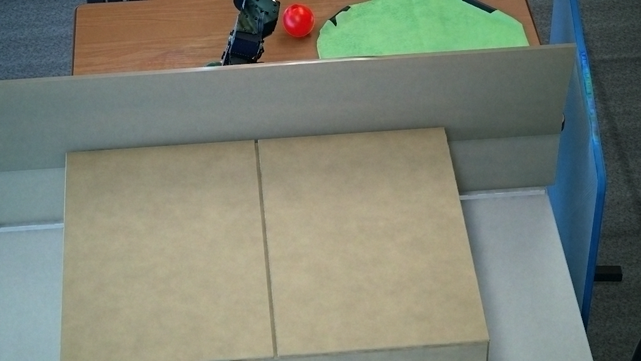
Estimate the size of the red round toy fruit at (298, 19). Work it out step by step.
Real span ~ 4.6 cm
Endpoints: (298, 4), (298, 36)
Span in pixels = 36 - 4 = 32 px
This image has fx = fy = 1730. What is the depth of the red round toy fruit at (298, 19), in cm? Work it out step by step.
Distance from the camera = focal length * real span / span in pixels = 1730 * 4.6 / 32 = 248.7 cm
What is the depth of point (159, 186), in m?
2.210
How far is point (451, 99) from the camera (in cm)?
224.8
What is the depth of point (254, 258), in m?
2.113
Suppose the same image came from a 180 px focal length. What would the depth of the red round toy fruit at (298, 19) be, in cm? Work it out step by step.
Distance from the camera = focal length * real span / span in pixels = 180 * 4.6 / 32 = 25.9 cm
